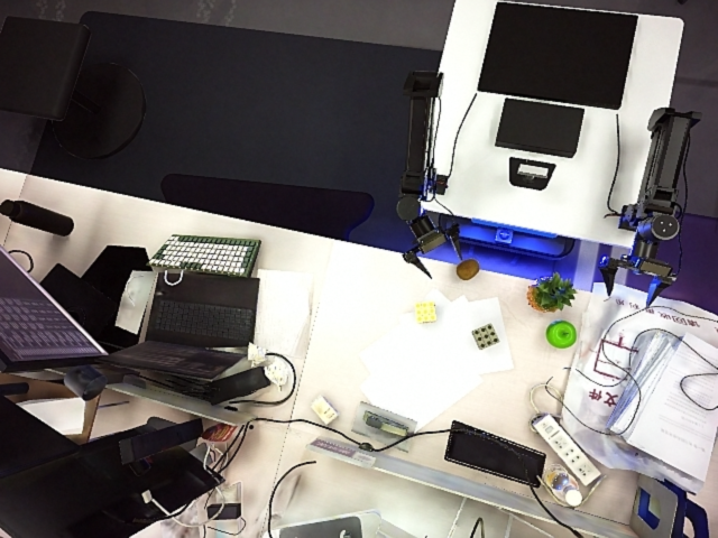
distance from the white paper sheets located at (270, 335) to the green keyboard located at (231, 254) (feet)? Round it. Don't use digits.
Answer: One foot
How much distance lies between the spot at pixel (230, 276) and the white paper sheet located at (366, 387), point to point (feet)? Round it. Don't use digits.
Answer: Two feet
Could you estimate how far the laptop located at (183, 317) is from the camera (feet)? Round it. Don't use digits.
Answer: Five feet
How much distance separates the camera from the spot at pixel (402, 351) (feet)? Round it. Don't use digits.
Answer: Five feet
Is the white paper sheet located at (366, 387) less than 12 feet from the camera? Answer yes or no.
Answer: Yes
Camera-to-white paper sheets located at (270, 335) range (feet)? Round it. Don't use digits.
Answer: Five feet
